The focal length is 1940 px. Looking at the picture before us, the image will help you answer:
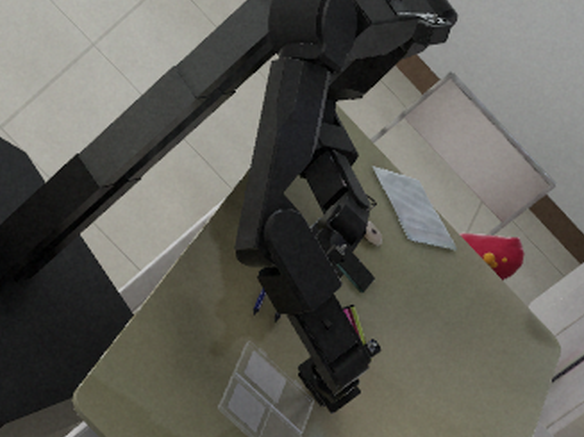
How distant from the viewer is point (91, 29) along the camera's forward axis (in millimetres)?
5168

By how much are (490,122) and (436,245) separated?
0.669 meters

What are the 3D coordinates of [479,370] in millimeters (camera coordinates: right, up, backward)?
(381, -308, -3927)

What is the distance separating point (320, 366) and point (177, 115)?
1.955 feet

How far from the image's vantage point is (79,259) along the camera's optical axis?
4072mm

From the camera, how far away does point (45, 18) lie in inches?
198.29

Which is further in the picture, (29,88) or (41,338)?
(29,88)

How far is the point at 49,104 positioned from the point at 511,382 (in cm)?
147.2

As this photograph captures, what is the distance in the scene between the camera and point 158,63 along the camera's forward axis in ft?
17.415

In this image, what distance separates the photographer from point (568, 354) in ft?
17.290

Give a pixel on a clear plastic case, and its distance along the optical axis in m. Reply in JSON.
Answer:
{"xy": [247, 405], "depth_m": 3.272}

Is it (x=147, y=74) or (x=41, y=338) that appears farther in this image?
(x=147, y=74)

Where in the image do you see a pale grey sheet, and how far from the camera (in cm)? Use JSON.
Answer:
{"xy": [417, 202], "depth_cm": 414.7}

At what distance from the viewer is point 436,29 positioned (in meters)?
3.296

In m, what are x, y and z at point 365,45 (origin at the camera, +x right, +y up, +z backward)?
(0.126, 0.298, -3.337)

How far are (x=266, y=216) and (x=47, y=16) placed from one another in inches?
82.86

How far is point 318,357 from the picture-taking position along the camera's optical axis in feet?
10.427

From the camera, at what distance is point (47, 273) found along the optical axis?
13.010 feet

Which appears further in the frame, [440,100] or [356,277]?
[440,100]
